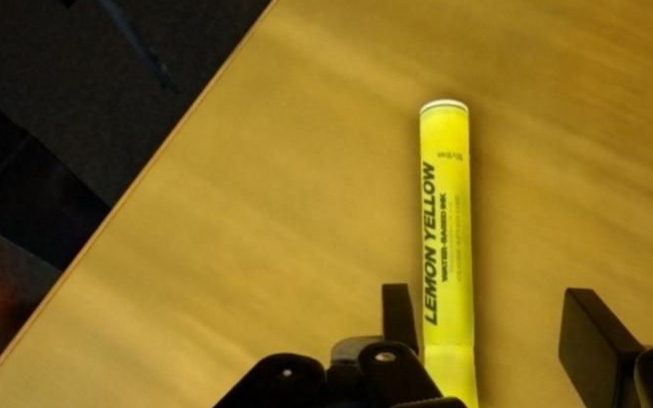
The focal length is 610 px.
**Question:** Quick one: depth of the yellow cylinder at pixel (449, 261)? [mm]
**Answer:** The yellow cylinder at pixel (449, 261) has a depth from the camera of 203 mm.

**Question:** Work out how far the surface at (217, 89) is from the camera's viewpoint. [mm]
**Answer:** The camera sees the surface at (217, 89) at a depth of 254 mm.

**Question:** Of the two, the surface at (650, 191) and the surface at (136, 161), which one is farther back?
**Answer:** Between the surface at (136, 161) and the surface at (650, 191), the one that lies farther from the camera is the surface at (136, 161).

